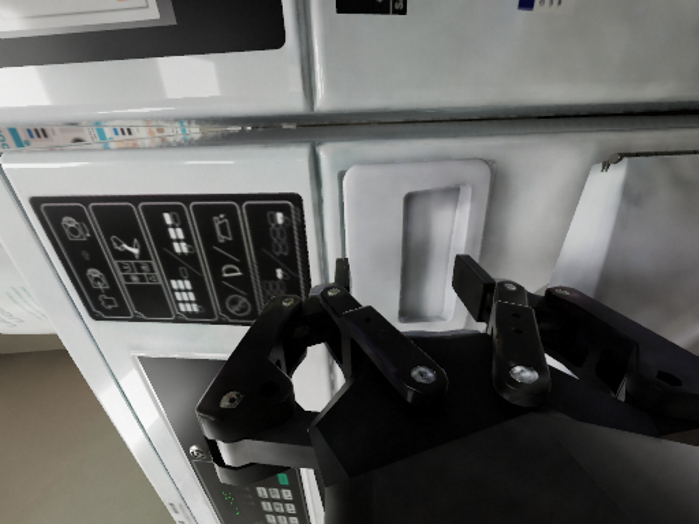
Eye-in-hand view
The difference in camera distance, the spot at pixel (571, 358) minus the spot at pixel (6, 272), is -6.8 in.
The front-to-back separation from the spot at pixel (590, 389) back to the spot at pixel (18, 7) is 2.9 in.
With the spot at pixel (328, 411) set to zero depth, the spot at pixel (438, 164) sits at 4.0 in.
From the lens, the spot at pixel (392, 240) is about 7.4 in away.
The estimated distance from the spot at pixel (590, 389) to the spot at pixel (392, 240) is 5.0 in.
